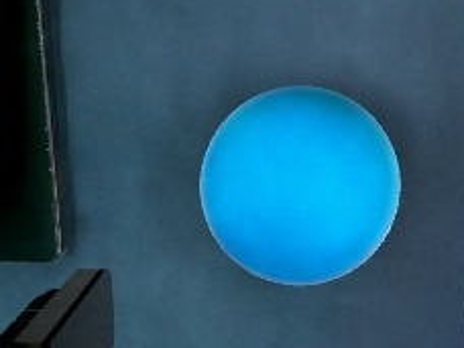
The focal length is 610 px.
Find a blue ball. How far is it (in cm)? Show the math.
Location: (298, 153)
Opposite edges: (229, 256), (370, 115)
Size in pixels = sqrt((370 - 229)^2 + (256 - 115)^2) = 199 px
Real size: about 5.9 cm
Distance = focal length * real size / size in pixels = 610 * 5.9 / 199 = 18.1 cm
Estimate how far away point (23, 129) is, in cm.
21.5
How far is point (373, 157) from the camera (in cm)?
17.3
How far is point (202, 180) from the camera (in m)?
0.186
